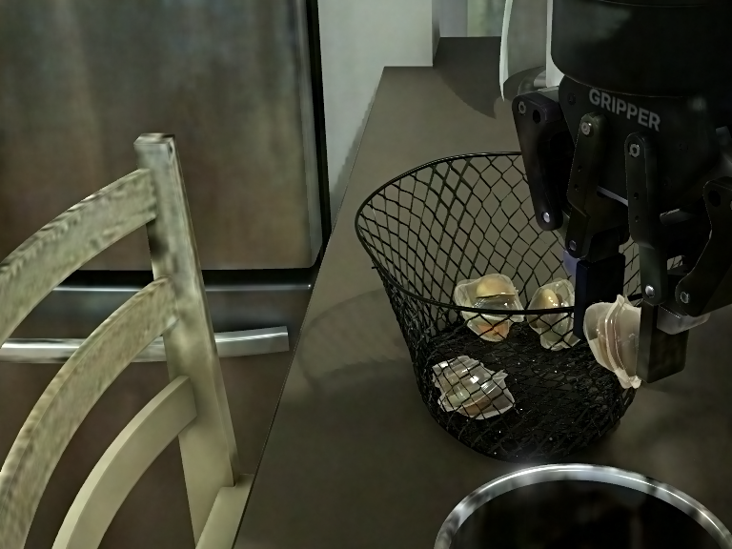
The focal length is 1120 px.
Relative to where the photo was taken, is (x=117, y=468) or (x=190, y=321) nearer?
(x=117, y=468)

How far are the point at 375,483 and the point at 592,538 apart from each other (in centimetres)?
35.8

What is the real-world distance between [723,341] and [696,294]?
0.312 m

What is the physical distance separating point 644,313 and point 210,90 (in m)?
0.826

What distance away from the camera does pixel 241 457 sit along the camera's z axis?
141.7 cm

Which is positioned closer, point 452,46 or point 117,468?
point 117,468

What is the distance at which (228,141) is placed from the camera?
4.002 feet

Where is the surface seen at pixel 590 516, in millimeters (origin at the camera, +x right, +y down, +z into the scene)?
(49, 52, 243)

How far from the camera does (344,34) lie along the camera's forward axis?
121.2cm

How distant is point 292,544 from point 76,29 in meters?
0.775

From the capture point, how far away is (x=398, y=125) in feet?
3.486

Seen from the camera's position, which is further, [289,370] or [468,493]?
[289,370]

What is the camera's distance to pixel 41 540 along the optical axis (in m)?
1.516

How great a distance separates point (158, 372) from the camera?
136.6cm

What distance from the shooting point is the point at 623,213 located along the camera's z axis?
0.465 m

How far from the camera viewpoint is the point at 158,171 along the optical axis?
94.8 centimetres

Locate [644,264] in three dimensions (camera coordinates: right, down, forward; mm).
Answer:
(107, -4, 432)

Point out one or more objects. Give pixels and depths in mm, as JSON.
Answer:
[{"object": "wooden chair", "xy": [85, 226], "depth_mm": 887}, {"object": "black wire basket", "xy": [610, 418], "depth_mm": 631}, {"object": "small packet", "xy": [599, 325], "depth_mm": 459}]
